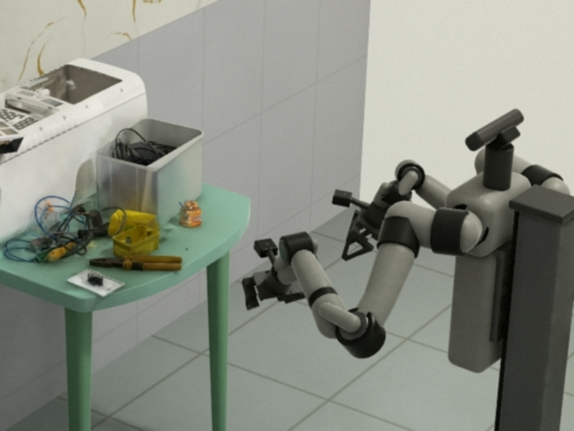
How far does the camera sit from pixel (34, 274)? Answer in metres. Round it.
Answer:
4.8 metres
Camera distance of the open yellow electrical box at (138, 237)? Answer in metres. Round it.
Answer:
5.0 metres
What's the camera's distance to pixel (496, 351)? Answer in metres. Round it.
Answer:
4.4 metres
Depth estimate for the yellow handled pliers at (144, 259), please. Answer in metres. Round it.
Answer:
4.9 metres
